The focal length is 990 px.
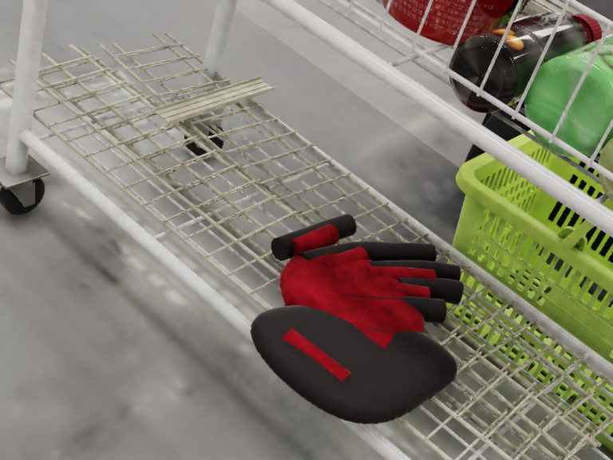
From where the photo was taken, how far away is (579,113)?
581 mm

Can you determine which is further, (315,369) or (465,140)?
(465,140)

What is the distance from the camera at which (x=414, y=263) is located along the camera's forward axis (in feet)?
2.835

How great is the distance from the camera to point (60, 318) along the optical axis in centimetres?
90.5

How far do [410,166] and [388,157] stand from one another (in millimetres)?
31

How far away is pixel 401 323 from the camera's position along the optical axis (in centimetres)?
79.7

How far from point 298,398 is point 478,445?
0.578 feet

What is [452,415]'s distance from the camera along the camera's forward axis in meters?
0.767

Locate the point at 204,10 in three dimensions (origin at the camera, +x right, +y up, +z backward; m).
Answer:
(-0.151, 0.325, -1.470)

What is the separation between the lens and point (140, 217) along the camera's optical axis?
1050mm

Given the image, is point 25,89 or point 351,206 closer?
point 25,89

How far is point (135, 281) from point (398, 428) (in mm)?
291

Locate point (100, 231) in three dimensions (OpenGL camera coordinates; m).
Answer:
(-0.211, -0.001, -1.015)

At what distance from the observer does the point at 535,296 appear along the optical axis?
951mm

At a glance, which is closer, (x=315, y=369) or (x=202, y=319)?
(x=315, y=369)

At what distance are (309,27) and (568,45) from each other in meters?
0.169

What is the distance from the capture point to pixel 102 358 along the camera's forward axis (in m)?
0.881
